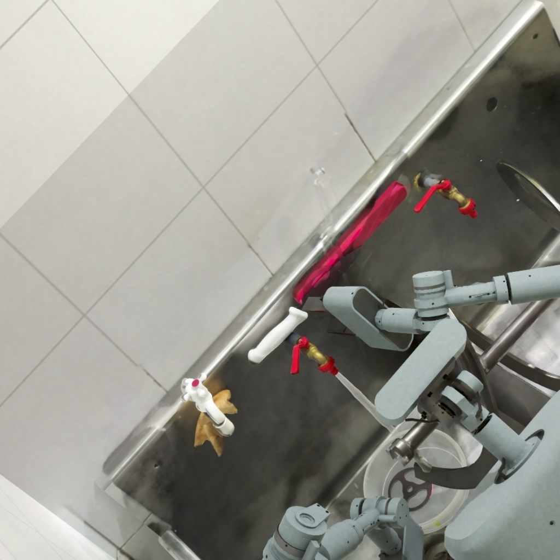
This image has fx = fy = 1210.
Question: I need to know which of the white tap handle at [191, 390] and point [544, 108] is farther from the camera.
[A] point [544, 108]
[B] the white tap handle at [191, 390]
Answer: A

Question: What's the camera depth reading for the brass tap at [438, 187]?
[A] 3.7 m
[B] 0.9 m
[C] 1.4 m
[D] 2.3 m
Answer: D

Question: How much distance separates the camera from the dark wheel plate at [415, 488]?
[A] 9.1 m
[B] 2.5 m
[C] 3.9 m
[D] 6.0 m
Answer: B

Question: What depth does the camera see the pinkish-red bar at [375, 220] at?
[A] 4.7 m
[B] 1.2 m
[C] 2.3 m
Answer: C

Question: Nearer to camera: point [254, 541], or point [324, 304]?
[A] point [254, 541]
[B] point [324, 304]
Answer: B

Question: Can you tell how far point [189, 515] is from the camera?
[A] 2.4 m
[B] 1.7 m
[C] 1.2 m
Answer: A

